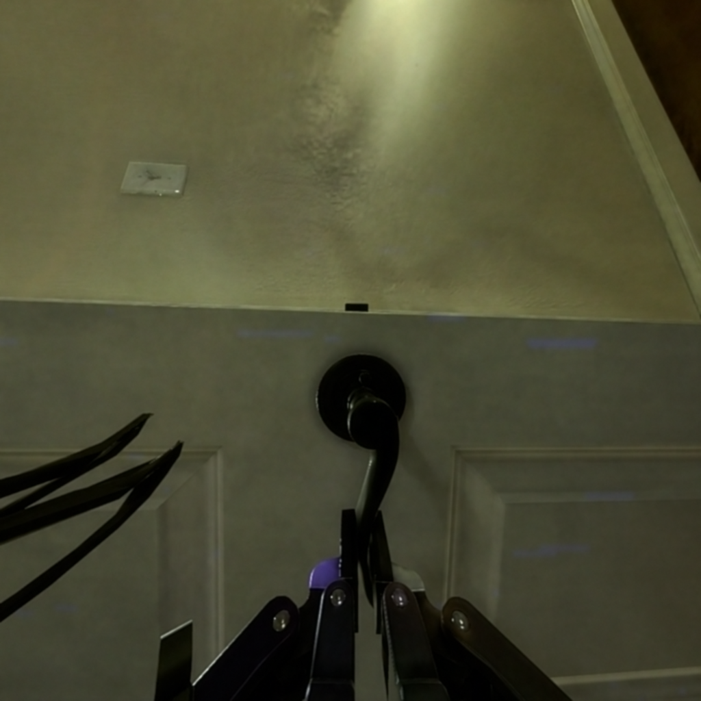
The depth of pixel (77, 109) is 492 mm.
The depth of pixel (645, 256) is 490 mm.
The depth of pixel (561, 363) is 165 mm.
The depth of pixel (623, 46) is 674 mm.
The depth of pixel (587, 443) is 170 mm.
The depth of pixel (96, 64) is 531 mm.
